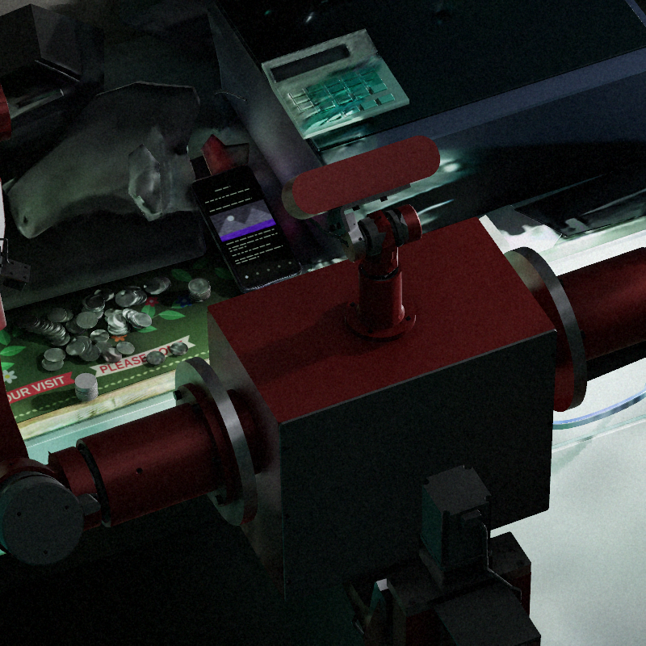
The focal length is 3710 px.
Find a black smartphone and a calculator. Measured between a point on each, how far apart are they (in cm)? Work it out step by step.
Black smartphone: at (234, 190), depth: about 437.3 cm
Calculator: at (322, 104), depth: about 426.2 cm
Difference across the image: about 13.6 cm
Depth difference = 437.3 - 426.2 = 11.1 cm
Total distance = sqrt(difference across the image^2 + depth difference^2) = sqrt(13.6^2 + 11.1^2) = 17.6 cm
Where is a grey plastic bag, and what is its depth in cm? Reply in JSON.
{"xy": [140, 129], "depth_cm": 439.8}
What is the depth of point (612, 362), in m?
3.859
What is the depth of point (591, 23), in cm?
435.2
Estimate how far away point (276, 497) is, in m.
3.723
